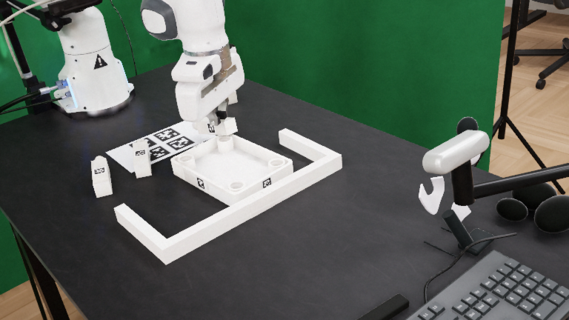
Depth estimate for the long black bar located at (390, 310), please.
29.3in
Estimate the distance between the camera and pixel (406, 178).
40.9in
What is the depth value of pixel (227, 128)?
46.0in
Tell me: pixel (62, 154) or pixel (329, 44), which is nearer the camera?
Pixel (62, 154)
Say the depth of the white desk leg located at (98, 173).
43.4in
dist pixel (406, 178) to the white desk leg located at (98, 173)?
23.2in
Camera distance of pixel (227, 0)?
81.6in
Is the separation between pixel (439, 61) and the camera under 190in? True or false?
True
